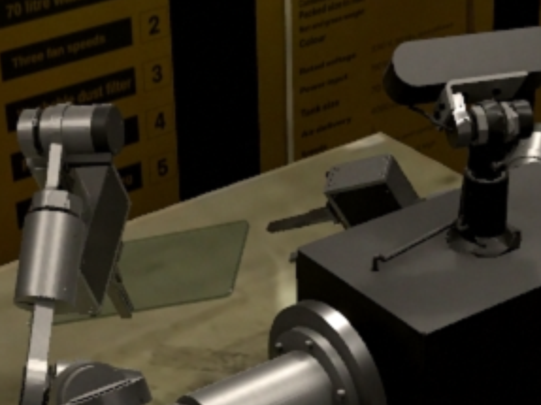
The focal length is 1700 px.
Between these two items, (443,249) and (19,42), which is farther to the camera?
(19,42)

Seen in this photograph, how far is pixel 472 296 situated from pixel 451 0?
1.558 meters

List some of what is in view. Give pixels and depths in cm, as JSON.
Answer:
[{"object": "translucent rectangular panel", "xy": [208, 268], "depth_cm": 200.7}]

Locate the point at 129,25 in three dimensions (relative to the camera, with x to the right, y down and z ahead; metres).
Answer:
(-0.203, -0.256, 2.481)

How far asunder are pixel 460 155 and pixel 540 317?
1.640m

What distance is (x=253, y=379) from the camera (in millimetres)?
1405

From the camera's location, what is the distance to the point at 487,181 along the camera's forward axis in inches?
57.47

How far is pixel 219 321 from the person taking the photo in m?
2.274

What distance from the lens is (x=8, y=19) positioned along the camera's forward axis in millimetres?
2357

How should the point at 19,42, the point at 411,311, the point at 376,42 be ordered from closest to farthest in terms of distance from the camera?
1. the point at 411,311
2. the point at 19,42
3. the point at 376,42

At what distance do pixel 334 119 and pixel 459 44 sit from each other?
139.6 cm

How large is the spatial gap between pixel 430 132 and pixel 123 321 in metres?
0.913

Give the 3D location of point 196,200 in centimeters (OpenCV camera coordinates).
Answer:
(-11.1, -0.3, 257.9)

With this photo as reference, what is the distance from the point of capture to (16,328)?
7.450 feet

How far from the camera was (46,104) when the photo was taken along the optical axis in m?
2.446

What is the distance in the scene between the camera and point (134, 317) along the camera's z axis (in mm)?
2288

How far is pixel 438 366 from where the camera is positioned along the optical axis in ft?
4.579

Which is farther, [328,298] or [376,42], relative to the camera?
[376,42]
